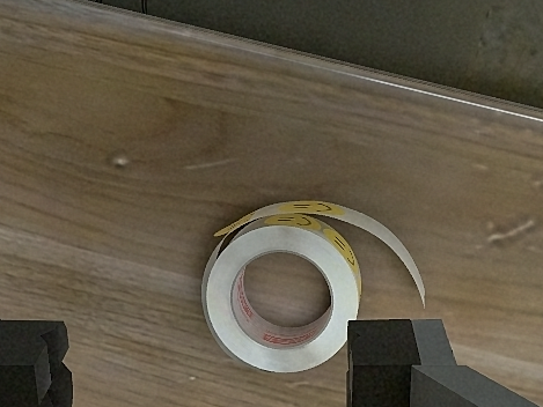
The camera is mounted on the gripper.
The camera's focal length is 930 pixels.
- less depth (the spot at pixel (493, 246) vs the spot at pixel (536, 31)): the spot at pixel (493, 246)
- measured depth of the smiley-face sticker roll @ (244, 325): 40 cm
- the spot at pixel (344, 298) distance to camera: 39 cm
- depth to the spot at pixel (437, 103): 40 cm
